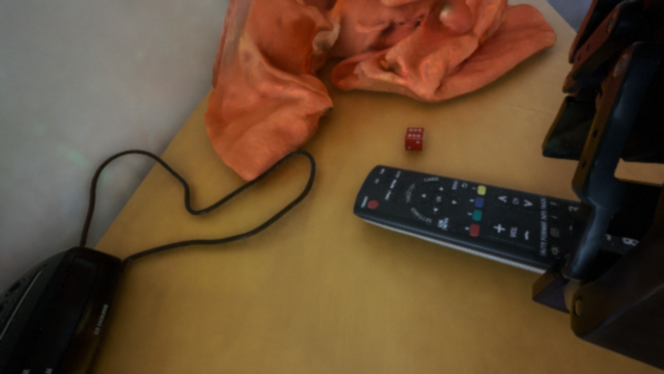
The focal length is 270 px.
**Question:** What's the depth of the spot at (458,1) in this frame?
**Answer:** 26.8 centimeters from the camera.

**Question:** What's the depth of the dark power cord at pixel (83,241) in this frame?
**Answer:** 23.5 centimeters from the camera.

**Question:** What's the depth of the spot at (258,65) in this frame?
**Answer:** 26.3 centimeters from the camera.

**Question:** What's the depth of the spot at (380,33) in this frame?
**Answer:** 31.4 centimeters from the camera.

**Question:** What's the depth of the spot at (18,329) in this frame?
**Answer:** 16.3 centimeters from the camera.

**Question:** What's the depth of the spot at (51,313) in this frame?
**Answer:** 17.5 centimeters from the camera.

